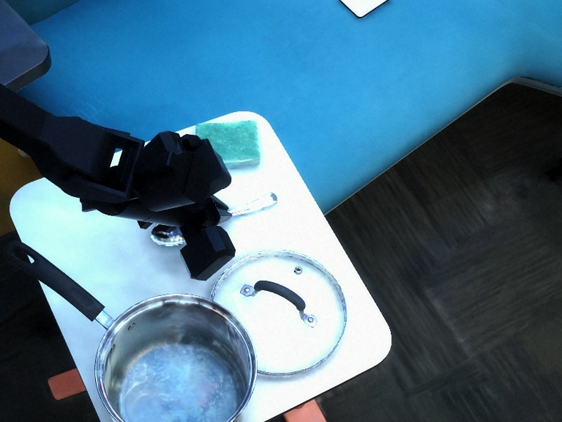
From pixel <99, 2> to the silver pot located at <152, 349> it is 0.71 meters.
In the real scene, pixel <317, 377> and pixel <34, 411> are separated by 0.78 meters, point to point.
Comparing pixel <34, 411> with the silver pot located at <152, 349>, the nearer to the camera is the silver pot located at <152, 349>.
